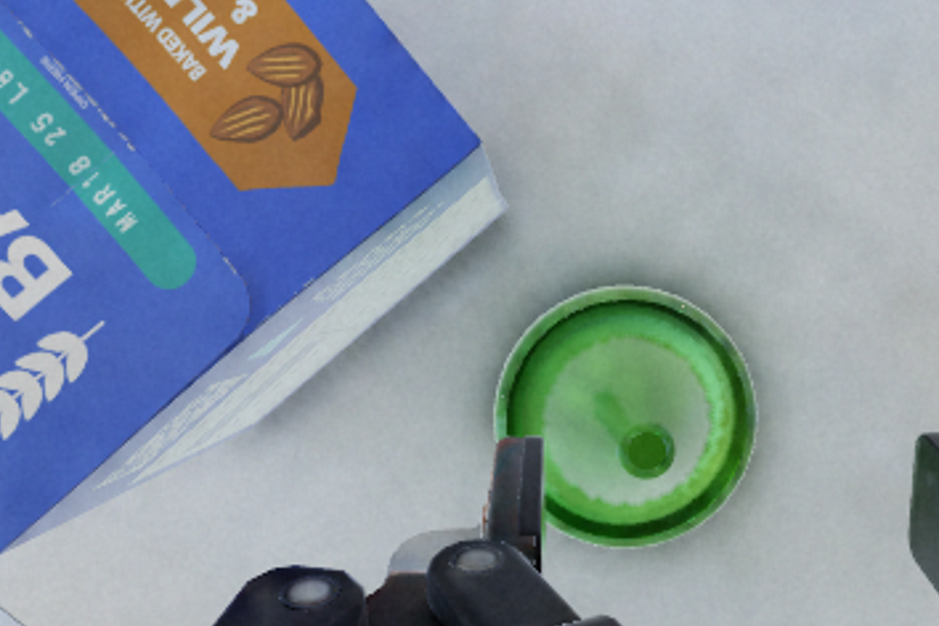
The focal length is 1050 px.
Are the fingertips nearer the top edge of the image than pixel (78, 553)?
Yes.
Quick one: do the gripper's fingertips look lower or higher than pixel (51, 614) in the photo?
Higher.
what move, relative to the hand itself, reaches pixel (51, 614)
16.4 cm to the left, then 8.5 cm down, then 9.5 cm forward.
